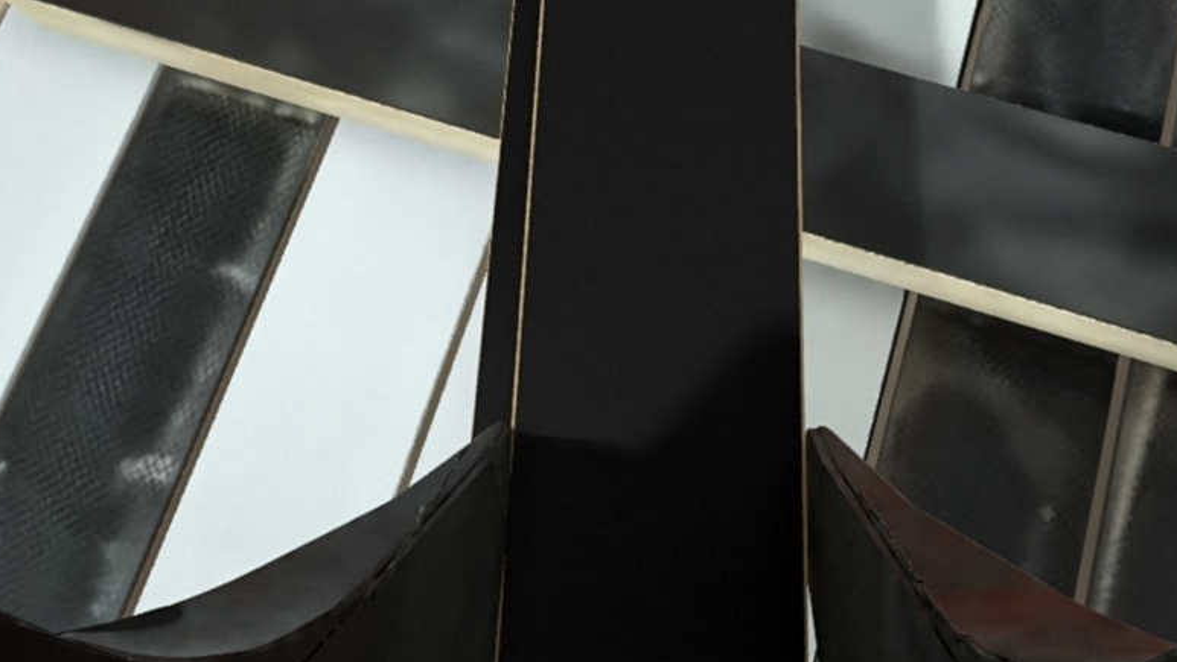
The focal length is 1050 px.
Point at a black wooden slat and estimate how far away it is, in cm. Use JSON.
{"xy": [708, 579], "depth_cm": 13.5}
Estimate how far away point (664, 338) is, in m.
0.14
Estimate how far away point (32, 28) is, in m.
0.26
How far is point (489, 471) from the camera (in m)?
0.13
